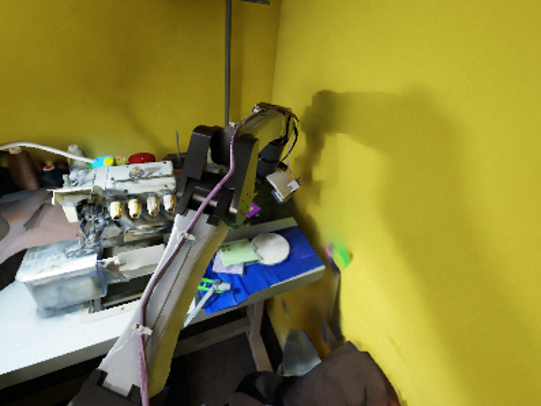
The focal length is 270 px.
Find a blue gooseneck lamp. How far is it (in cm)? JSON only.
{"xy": [98, 161], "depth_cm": 55.8}
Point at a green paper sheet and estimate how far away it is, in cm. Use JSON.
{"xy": [237, 250], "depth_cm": 63.4}
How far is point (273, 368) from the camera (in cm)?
108.9
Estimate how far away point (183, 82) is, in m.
0.800
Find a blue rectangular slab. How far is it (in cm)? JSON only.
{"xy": [250, 281], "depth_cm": 58.1}
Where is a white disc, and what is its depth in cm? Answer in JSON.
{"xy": [270, 245], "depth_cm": 66.7}
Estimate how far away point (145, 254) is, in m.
0.498
